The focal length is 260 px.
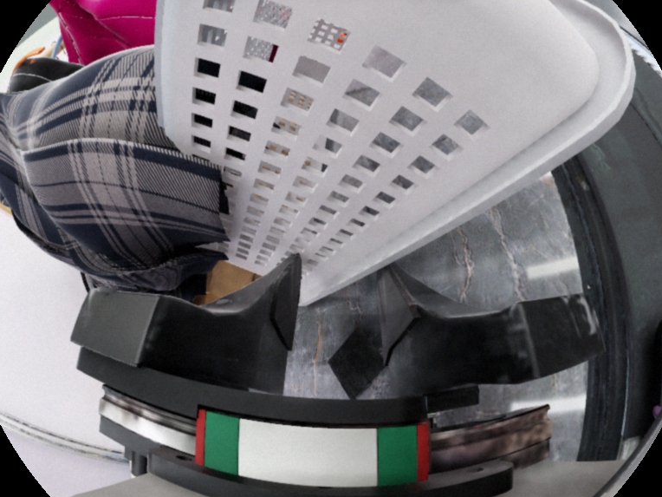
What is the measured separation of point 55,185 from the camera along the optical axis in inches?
2.64

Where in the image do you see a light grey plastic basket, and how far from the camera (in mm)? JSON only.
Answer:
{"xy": [539, 83], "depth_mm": 38}

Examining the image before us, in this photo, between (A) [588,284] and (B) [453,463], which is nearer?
(B) [453,463]

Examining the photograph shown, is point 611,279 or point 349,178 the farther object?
point 349,178

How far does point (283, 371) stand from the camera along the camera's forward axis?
11.4cm

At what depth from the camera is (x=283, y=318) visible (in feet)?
0.349

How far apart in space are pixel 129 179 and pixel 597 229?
0.224 m

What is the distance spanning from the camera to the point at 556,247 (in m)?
0.098

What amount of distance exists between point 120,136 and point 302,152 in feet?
0.249

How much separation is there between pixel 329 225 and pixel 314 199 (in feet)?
0.059

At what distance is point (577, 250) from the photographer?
0.096m

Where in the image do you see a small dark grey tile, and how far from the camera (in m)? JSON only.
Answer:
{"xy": [360, 357], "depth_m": 0.160}

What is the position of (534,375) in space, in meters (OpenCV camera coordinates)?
(0.027, 0.017, 0.024)

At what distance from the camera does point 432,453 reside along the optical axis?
0.026m

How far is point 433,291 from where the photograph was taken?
87 mm

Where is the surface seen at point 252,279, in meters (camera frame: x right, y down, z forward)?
(-0.100, 0.040, 0.318)

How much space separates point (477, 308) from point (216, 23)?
0.331ft

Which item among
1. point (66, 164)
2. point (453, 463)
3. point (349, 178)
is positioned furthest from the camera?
point (349, 178)

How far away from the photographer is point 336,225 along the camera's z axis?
113 mm
